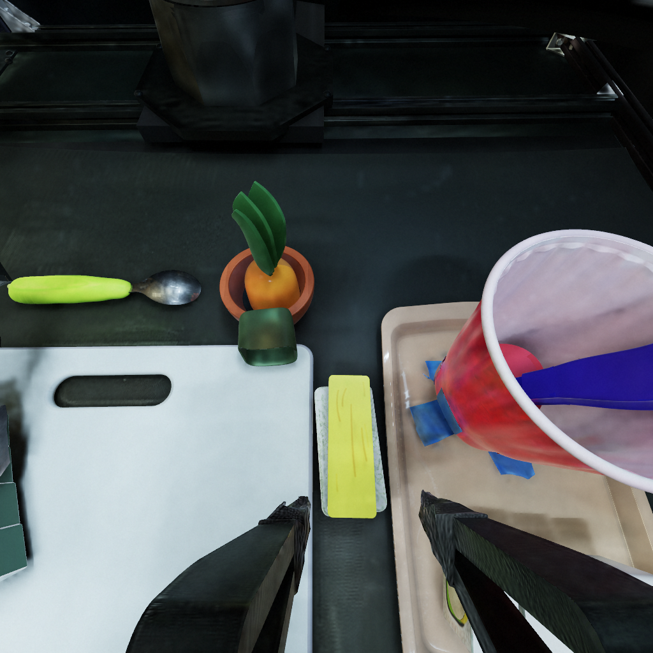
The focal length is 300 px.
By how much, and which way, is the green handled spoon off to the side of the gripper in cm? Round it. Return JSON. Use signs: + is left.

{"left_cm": 19}

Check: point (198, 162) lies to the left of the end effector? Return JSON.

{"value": true}

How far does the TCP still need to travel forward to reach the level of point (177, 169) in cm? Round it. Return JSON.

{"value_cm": 19}

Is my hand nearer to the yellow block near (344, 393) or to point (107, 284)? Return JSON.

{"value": "yellow block near (344, 393)"}

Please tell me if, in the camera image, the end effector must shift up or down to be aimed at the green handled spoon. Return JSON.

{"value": "up"}

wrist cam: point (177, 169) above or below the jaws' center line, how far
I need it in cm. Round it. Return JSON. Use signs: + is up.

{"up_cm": 22}

